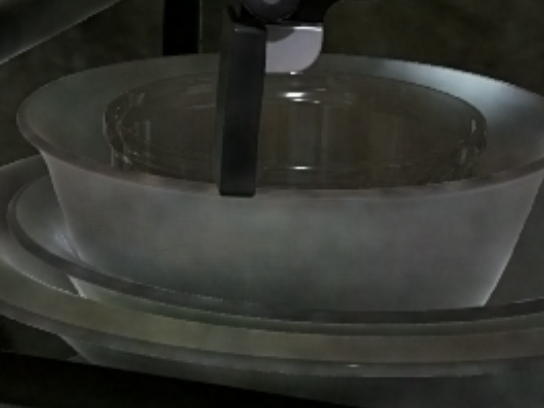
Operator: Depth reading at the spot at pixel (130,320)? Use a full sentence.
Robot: The picture puts the spot at pixel (130,320) at a depth of 1.16 metres.
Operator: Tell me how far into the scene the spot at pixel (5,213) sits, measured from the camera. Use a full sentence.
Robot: The distance from the camera to the spot at pixel (5,213) is 1.27 metres.
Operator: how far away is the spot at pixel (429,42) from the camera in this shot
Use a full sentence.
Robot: From the viewpoint of this photo, the spot at pixel (429,42) is 1.44 metres away.
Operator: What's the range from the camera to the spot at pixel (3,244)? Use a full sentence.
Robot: The spot at pixel (3,244) lies at roughly 1.25 metres from the camera.
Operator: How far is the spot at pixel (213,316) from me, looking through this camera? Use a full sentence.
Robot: From the viewpoint of this photo, the spot at pixel (213,316) is 1.18 metres away.
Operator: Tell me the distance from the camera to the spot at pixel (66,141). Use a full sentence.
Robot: The camera is separated from the spot at pixel (66,141) by 1.25 metres.
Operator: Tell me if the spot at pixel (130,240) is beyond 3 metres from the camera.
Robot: nope
